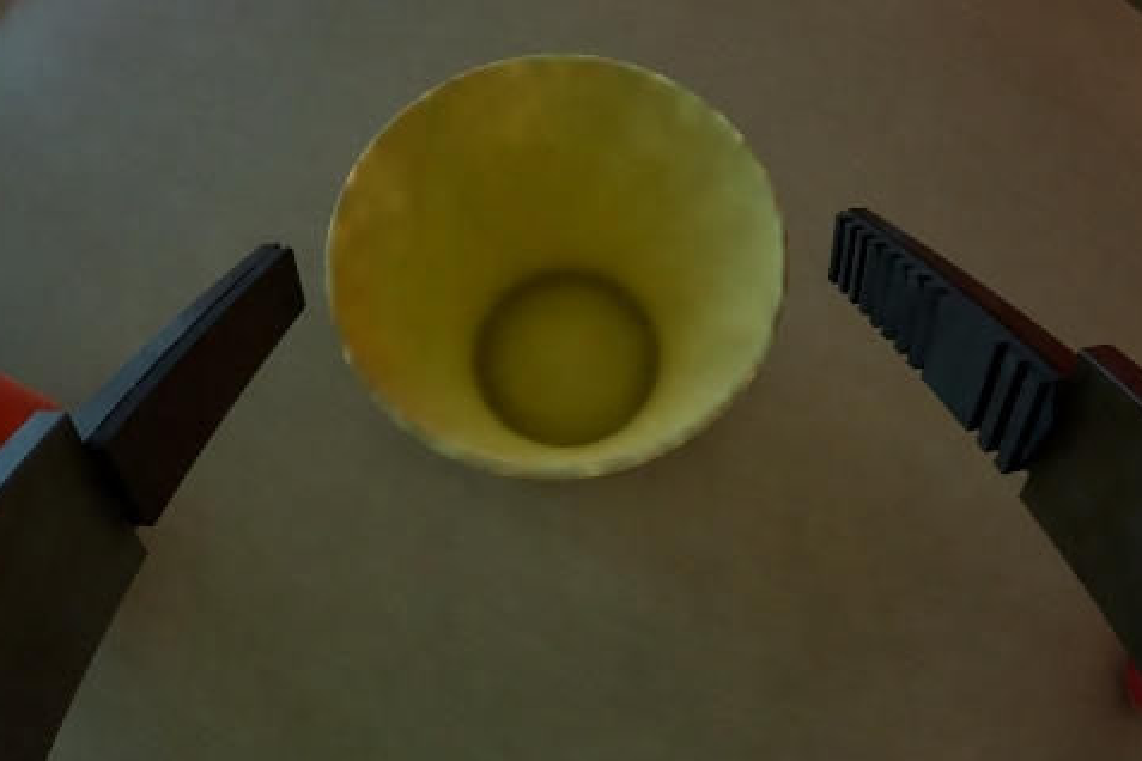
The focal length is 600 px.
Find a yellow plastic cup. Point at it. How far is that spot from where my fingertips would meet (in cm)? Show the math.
Where the fingertips would meet: at (566, 255), depth ~ 9.6 cm
Yellow plastic cup: at (496, 226), depth ~ 14.5 cm
Forward = object depth - fingertip depth = 14.5 - 9.6 = 4.9 cm
Right of the fingertips ~ -1.8 cm
Down from the fingertips ~ -1.3 cm
Straight-line distance = sqrt(forward**2 + right**2 + down**2) = sqrt(4.9**2 + (-1.8)**2 + (-1.3)**2) = 5.4 cm
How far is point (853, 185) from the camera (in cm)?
19.0
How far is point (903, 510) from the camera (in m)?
0.16
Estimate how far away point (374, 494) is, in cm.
16.0
